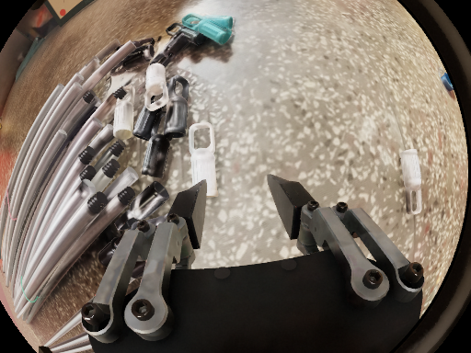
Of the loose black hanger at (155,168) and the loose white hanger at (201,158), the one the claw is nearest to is the loose white hanger.
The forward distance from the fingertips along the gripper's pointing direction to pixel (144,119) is nine centimetres.
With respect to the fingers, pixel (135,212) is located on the left.
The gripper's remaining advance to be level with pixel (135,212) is four centimetres.
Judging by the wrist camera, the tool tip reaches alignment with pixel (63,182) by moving down.
